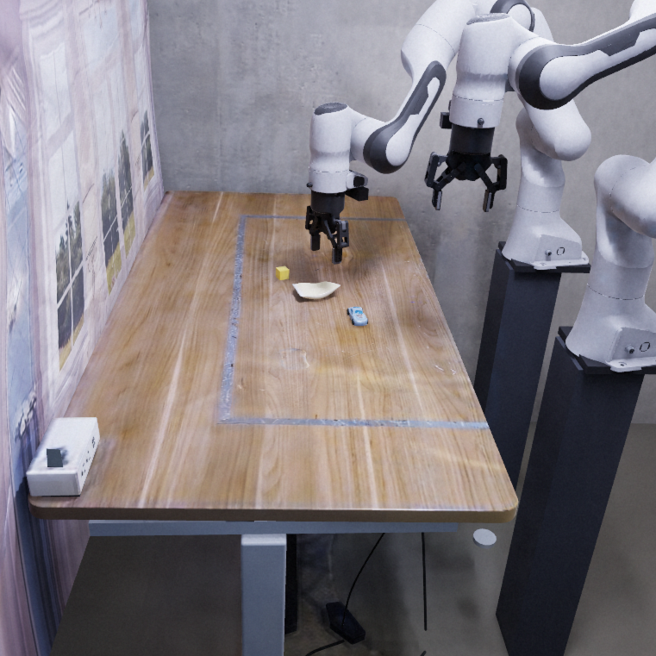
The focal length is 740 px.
The estimated depth of the spot at pixel (459,365) from the camera is 1.48 metres.
The additional distance from the camera to the spot at pixel (228,7), beyond the spot at pixel (609,196), is 0.75 metres.
From the lens, the spot at pixel (153,326) is about 1.57 metres away.
The front-to-back separation from the spot at pixel (25,523) back to the spot at pixel (102,309) is 0.38 metres.
From where the picture was taken, the spot at pixel (245,246) is about 1.98 metres away.
